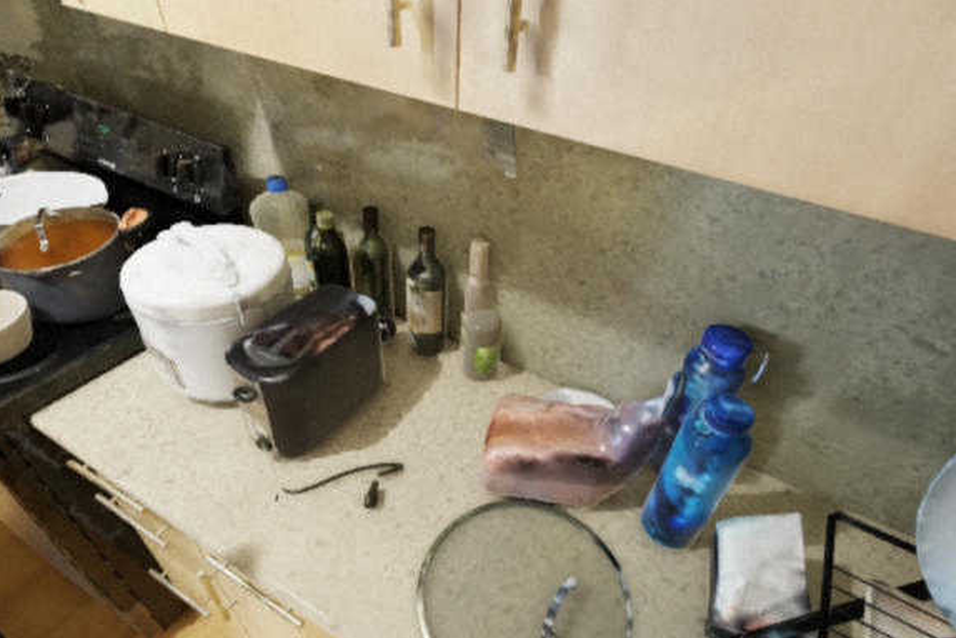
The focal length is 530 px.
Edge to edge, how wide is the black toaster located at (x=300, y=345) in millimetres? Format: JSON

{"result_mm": 272}

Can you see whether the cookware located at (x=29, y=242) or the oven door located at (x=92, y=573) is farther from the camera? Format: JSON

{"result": "oven door"}

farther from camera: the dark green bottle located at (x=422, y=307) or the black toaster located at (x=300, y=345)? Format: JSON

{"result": "dark green bottle"}

